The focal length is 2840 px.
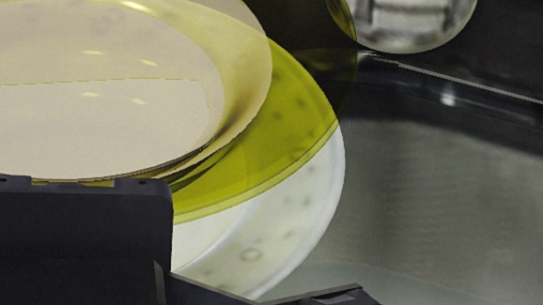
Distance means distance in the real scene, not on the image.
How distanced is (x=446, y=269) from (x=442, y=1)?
0.457 ft

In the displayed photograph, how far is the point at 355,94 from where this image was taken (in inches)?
48.65

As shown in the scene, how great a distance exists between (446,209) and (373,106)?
0.06 m

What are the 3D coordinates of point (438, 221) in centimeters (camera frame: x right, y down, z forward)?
(7.4, 3.1, 126.2)

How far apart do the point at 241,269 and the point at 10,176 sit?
0.558 ft

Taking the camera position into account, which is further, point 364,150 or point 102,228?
point 364,150

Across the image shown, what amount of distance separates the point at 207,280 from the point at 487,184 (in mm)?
214

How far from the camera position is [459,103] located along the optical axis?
1.22 meters

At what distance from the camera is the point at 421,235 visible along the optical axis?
1270mm

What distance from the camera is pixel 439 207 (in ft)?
4.13

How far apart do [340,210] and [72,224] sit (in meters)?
0.37

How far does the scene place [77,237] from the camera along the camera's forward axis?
917 millimetres

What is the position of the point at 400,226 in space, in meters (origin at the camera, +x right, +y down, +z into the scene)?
(0.058, 0.033, 1.272)

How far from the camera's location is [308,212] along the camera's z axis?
1092mm

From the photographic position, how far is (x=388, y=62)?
122.0cm

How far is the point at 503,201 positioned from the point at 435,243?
44mm

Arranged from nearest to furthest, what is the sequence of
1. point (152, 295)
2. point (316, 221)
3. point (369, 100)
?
point (152, 295) < point (316, 221) < point (369, 100)

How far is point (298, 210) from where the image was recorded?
3.588 feet

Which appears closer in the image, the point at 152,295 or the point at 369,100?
the point at 152,295

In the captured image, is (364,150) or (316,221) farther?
(364,150)

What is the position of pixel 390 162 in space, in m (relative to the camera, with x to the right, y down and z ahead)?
(0.053, 0.005, 1.253)

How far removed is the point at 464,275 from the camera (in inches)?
50.17

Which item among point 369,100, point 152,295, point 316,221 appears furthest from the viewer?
point 369,100
